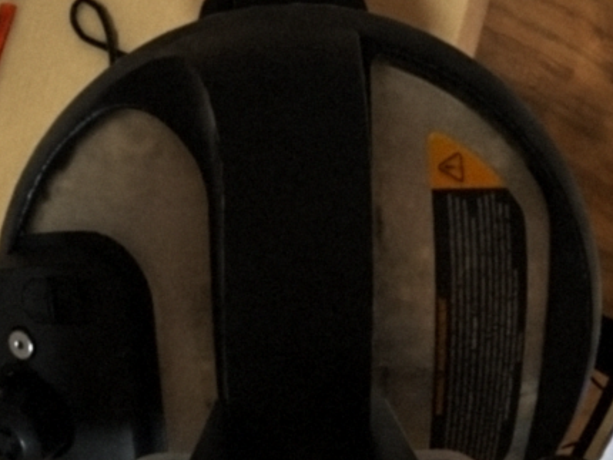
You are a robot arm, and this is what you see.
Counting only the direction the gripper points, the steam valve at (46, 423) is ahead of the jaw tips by 0.01 meters.
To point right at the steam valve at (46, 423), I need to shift 0.08 meters to the left and 0.01 meters down.
